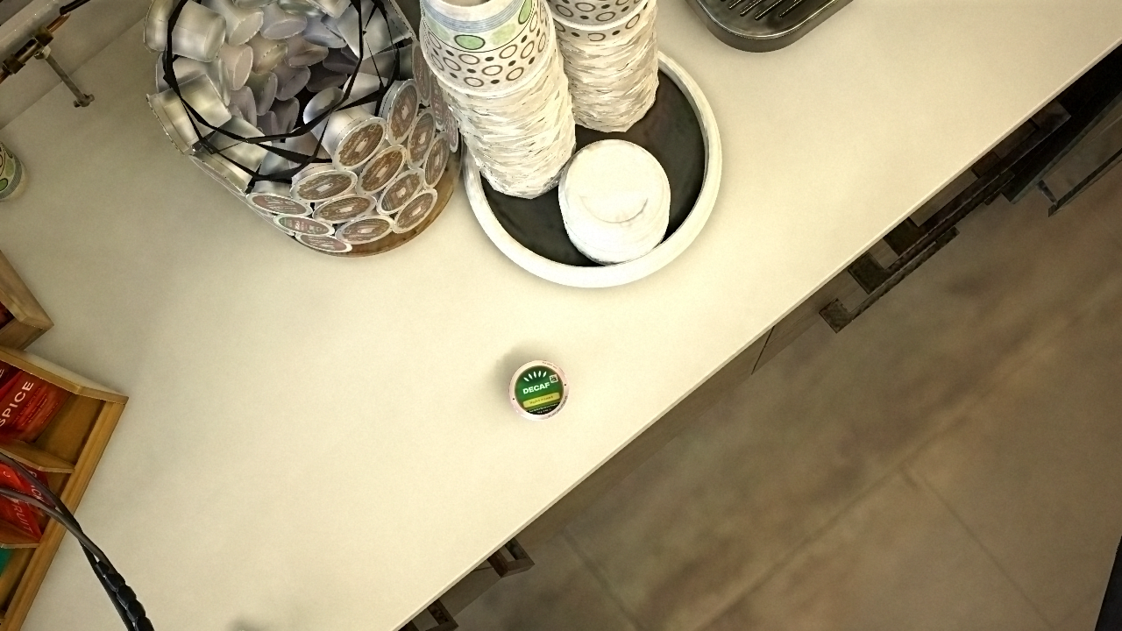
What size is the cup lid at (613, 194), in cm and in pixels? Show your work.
Physical size ≈ 9.3 cm
Edge pixels: (558, 194), (670, 194)
Apparent size = 670 − 558 = 112 px
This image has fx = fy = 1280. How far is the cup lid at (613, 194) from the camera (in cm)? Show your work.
Distance = focal length × physical size / apparent size = 1280 × 9.3 / 112 = 106.3 cm
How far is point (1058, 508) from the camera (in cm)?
189.5
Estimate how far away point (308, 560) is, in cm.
111.5
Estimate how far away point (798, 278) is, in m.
1.116
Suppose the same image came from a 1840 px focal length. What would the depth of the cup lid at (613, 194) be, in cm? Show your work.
Distance = focal length × physical size / apparent size = 1840 × 9.3 / 112 = 152.8 cm
